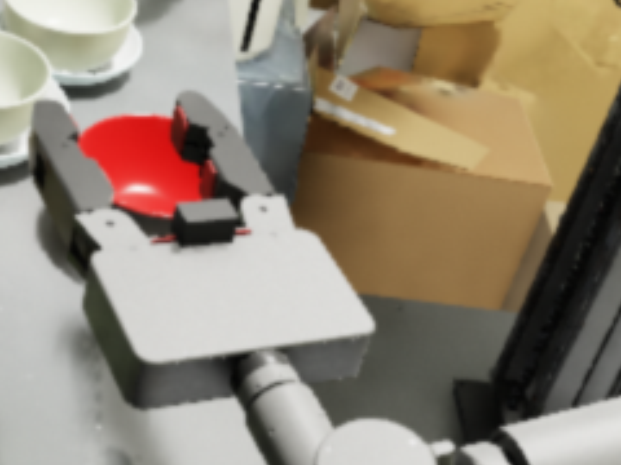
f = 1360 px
> What is the true 3D distance from point column 472, row 158 to point column 234, row 133?
A) 1.2 m B) 0.1 m C) 0.3 m D) 0.6 m
A
> Based on this photo, what's the distance between point column 296, row 192 and point column 492, row 37?
A) 0.6 m B) 2.2 m C) 1.1 m D) 0.3 m
A
> What's the depth of point column 81, row 458 in this frame?
A) 0.6 m B) 0.3 m C) 2.0 m D) 1.1 m
D
> If you measured from the camera, would point column 296, row 192 or point column 234, row 133 be closer?
A) point column 296, row 192 B) point column 234, row 133
B
